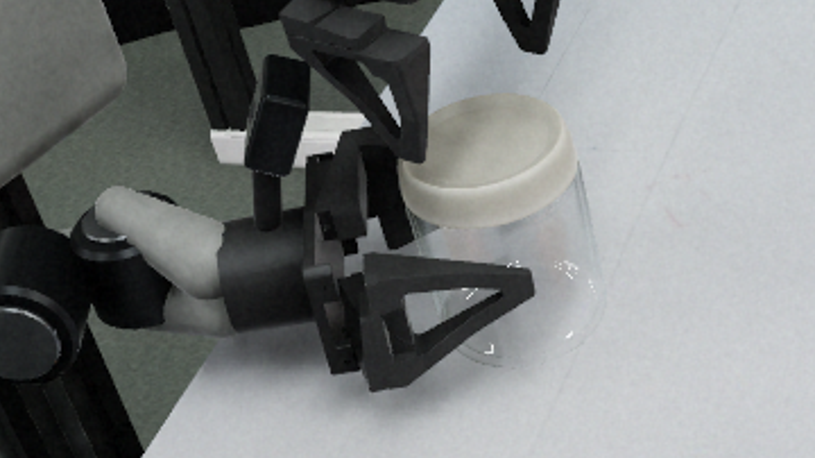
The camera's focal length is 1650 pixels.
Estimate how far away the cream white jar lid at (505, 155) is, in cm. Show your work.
True size ≈ 8.1 cm
Edge pixels: (400, 182), (572, 139)
Size in pixels = sqrt((572 - 400)^2 + (182 - 139)^2) = 177 px
Distance from the camera = focal length * true size / size in pixels = 1650 * 8.1 / 177 = 75.5 cm
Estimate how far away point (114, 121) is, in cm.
247.9
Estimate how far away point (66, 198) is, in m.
2.33
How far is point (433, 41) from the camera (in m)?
1.08
